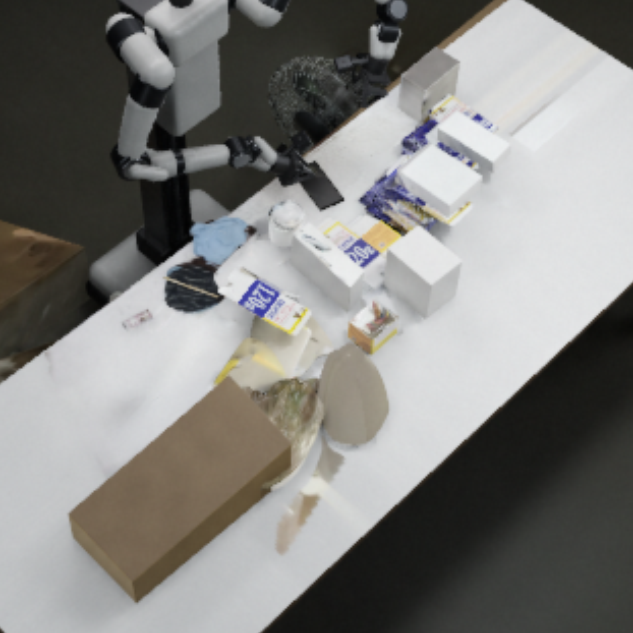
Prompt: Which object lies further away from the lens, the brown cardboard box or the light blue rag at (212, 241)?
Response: the light blue rag

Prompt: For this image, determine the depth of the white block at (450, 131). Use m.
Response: 3.72m

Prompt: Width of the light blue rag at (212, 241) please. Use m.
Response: 0.14m

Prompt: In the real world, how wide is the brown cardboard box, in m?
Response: 0.25m

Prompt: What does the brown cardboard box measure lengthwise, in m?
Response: 0.50m

